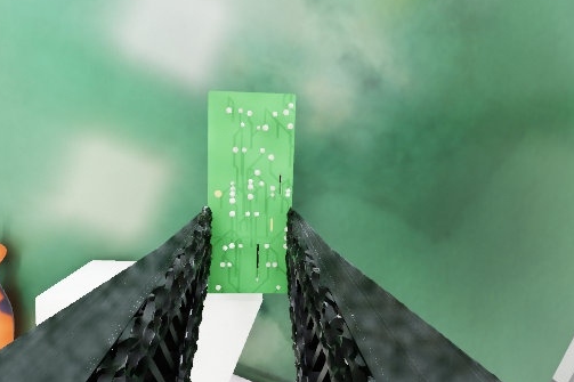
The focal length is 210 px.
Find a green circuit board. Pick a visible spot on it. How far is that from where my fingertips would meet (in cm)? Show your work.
Where the fingertips would meet: at (249, 219), depth ≈ 10.0 cm
Green circuit board: at (259, 118), depth ≈ 8.7 cm
Ahead = object depth - fingertip depth = 8.7 - 10.0 = -1.3 cm
Right of the fingertips ≈ 0.5 cm
Down from the fingertips ≈ -4.4 cm
Distance = √(ahead² + right² + down²) = √((-1.3)² + 0.5² + (-4.4)²) = 4.6 cm
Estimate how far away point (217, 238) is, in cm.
9.0
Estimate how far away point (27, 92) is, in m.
0.150
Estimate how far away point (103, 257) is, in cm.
16.0
